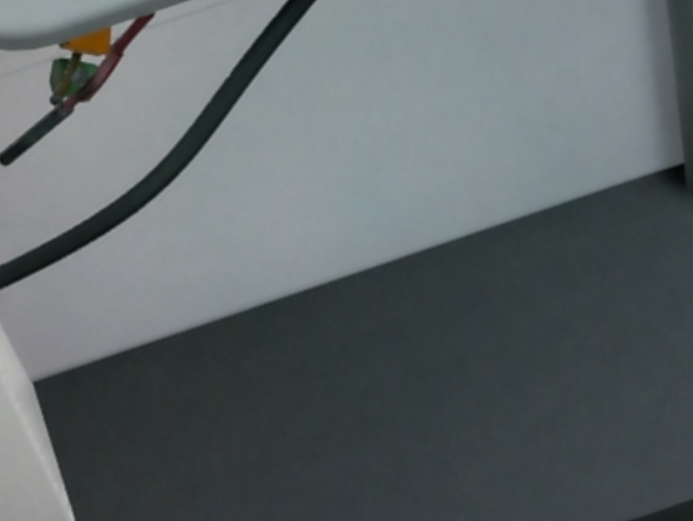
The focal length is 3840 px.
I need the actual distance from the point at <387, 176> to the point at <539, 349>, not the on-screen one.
0.13 metres.
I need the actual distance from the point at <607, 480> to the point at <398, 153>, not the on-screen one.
0.18 metres.
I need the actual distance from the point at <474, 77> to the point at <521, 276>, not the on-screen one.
0.19 metres.
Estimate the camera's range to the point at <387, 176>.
1.46 metres.
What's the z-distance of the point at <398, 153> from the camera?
1.44 metres.
